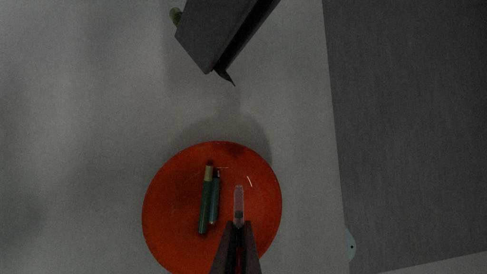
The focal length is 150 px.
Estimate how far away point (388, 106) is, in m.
1.224
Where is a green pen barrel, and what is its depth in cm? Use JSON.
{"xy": [208, 180], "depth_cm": 18.6}
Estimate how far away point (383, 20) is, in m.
1.277
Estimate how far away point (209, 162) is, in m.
0.198
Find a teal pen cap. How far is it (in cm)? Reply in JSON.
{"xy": [210, 219], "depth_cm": 19.0}
